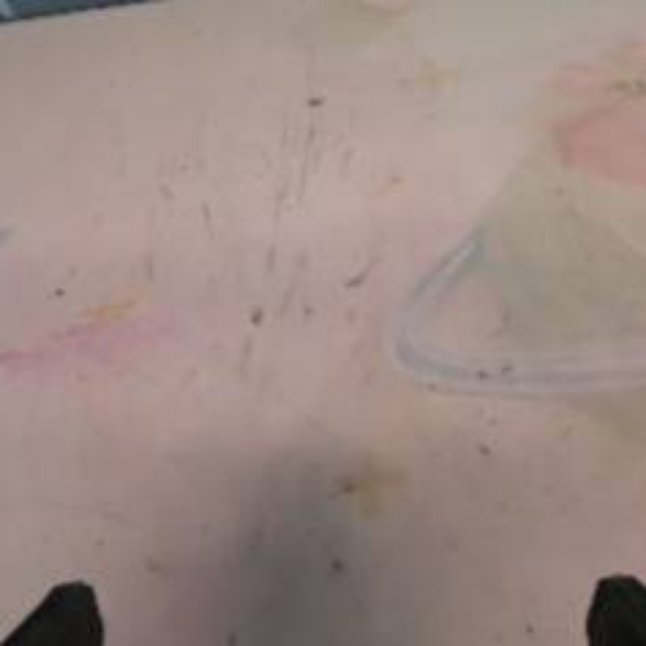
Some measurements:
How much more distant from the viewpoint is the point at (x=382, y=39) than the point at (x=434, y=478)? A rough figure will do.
15 cm
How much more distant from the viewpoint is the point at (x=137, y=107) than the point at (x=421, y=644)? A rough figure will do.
17 cm
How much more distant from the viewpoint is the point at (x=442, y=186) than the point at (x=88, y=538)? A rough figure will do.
7 cm
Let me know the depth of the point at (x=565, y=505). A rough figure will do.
20 cm
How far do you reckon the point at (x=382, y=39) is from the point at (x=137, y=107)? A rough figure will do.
14 cm
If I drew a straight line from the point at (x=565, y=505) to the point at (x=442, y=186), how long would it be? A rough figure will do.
15 cm
